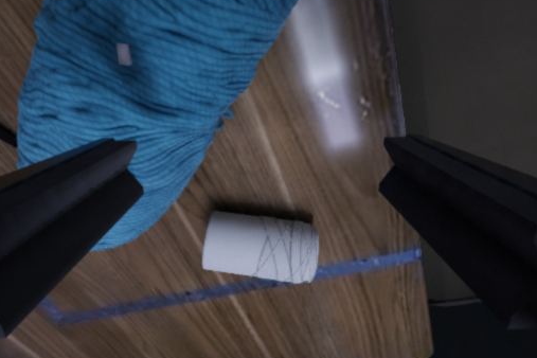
Measured from the fingertips in the gripper frame, the white thread spool at pixel 255,243 lies one centimetre to the left, eleven centimetres down and eleven centimetres forward.
Measured from the fingertips in the gripper frame, pixel 65,316 lies twenty-six centimetres to the left, twenty-eight centimetres down and twenty-one centimetres forward.
Measured from the fingertips in the gripper frame, pixel 283,229 lies two centimetres to the right, ten centimetres down and twelve centimetres forward.
